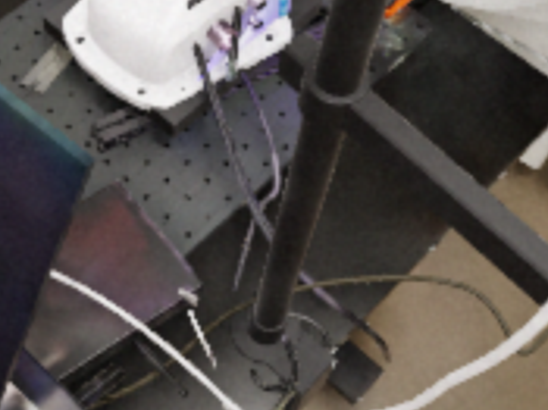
**Question:** Now find how far the surface at x=408, y=377 is from the surface at x=117, y=327.
**Answer:** 921 mm

**Question:** Is the surface at x=408, y=377 or is the surface at x=286, y=292 the farther one from the camera?
**Answer:** the surface at x=408, y=377

**Question:** Distance from the surface at x=299, y=323 to the surface at x=286, y=292?
**Answer:** 111 mm

**Question:** Compute the norm of the vector from the surface at x=129, y=107 to the surface at x=223, y=4.
**Answer:** 132 mm

**Question:** For this image, determine the depth of the surface at x=299, y=323.
**Answer:** 866 mm

**Question:** what is distance of the surface at x=129, y=107 to the camera
**Answer:** 916 mm

**Question:** Looking at this photo, what's the depth of the surface at x=299, y=355?
**Answer:** 855 mm

**Question:** What's the depth to the surface at x=223, y=4?
**Answer:** 864 mm

